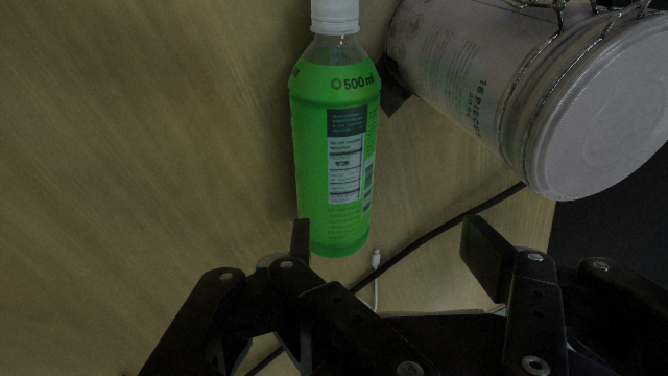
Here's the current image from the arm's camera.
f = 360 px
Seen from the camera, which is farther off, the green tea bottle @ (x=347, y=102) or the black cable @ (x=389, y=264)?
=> The black cable is the more distant one.
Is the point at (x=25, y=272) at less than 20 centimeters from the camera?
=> no
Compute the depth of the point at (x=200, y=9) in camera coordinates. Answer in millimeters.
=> The point at (x=200, y=9) sits about 236 millimeters away.
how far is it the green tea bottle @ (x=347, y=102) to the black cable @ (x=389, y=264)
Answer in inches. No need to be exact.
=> About 10 inches.
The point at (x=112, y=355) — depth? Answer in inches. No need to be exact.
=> That's 16 inches.
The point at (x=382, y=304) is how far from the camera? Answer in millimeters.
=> Maybe 506 millimeters.
